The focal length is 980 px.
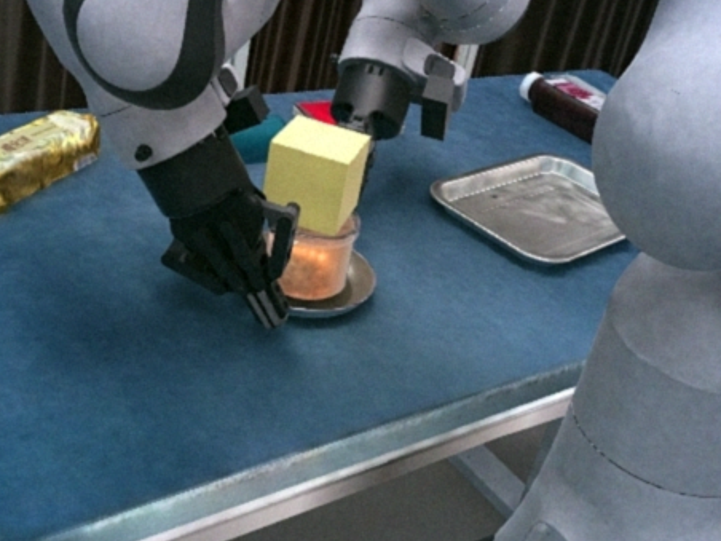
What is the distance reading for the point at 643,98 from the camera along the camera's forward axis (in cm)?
39.7

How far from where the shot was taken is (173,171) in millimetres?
720

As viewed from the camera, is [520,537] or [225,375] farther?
[225,375]

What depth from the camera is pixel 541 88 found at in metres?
1.369

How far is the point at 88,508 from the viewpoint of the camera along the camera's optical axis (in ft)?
2.067

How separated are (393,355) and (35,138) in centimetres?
41.6

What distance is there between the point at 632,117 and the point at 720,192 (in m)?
0.047

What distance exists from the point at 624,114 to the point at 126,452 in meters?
0.428

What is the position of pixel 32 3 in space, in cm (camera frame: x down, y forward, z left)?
(-18.4, 67.6, 22.6)

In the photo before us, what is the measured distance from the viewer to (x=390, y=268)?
0.955 metres

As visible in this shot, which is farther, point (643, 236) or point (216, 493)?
point (216, 493)

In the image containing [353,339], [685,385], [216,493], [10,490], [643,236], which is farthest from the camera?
[353,339]

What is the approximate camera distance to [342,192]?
0.824 m

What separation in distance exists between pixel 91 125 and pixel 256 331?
1.097 feet

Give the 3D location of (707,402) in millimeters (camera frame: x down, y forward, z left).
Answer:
(67, 496, -174)

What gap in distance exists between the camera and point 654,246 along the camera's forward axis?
16.34 inches

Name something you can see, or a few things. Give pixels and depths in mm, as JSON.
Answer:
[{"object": "yellow cube", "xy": [326, 185], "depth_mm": 825}, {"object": "silver tray", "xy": [541, 205], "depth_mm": 1139}, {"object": "dark juice bottle", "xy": [567, 112], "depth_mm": 1343}, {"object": "yellow snack package", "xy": [70, 146], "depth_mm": 985}]

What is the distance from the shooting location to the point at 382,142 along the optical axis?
3.968 feet
